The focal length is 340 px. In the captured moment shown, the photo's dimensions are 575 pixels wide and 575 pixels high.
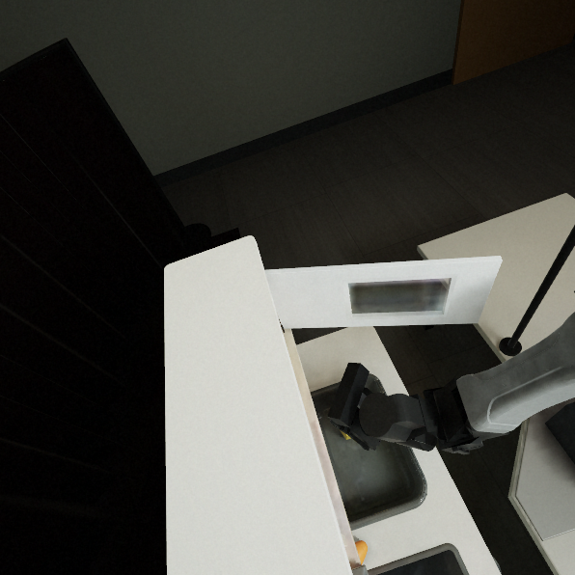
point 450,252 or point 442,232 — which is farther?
point 442,232

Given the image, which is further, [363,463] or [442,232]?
[442,232]

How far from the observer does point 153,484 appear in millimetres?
1215

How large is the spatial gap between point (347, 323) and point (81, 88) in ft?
4.872

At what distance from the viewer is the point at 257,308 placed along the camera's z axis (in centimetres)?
37.2

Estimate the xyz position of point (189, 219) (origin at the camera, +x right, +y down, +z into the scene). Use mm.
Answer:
(-621, -434, 2143)

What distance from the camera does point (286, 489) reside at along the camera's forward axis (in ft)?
0.855

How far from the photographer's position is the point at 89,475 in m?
1.147

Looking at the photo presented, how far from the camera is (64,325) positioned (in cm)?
128.8

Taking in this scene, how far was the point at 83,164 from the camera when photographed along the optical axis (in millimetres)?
1420

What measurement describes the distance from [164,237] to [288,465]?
1.745 meters

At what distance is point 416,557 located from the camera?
0.521 m

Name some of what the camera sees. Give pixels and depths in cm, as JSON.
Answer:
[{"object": "microwave door", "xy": [425, 291], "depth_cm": 41.3}]

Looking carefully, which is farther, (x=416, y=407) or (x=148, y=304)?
(x=148, y=304)

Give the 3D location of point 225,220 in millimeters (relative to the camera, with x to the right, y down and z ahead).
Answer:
(-377, -410, 2052)

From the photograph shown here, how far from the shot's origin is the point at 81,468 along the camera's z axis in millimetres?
1116

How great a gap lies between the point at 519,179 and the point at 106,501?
228.6 cm

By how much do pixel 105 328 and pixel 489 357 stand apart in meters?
1.514
